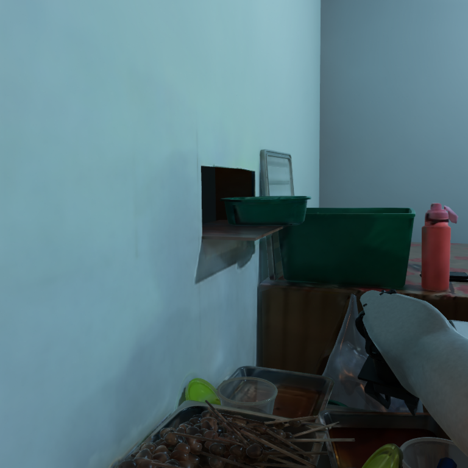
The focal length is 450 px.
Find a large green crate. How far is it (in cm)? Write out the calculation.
Position in the image: (328, 240)
Edges: (279, 248), (410, 248)
Span in pixels = 410 − 279 = 131 px
True span ≈ 43.4 cm
Depth = focal length × true span / span in pixels = 450 × 43.4 / 131 = 149.1 cm
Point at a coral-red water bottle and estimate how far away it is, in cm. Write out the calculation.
Position in the image: (436, 264)
Edges: (435, 290), (436, 223)
Span in pixels = √((436 − 435)² + (290 − 223)²) = 67 px
True span ≈ 21.9 cm
Depth = focal length × true span / span in pixels = 450 × 21.9 / 67 = 147.1 cm
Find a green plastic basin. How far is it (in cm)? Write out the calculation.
Position in the image: (276, 213)
Edges: (225, 210), (306, 210)
Span in pixels = 306 − 225 = 81 px
True span ≈ 24.6 cm
Depth = focal length × true span / span in pixels = 450 × 24.6 / 81 = 136.7 cm
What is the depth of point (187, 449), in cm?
73.8
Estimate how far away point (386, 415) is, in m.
1.033
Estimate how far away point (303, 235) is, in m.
1.579
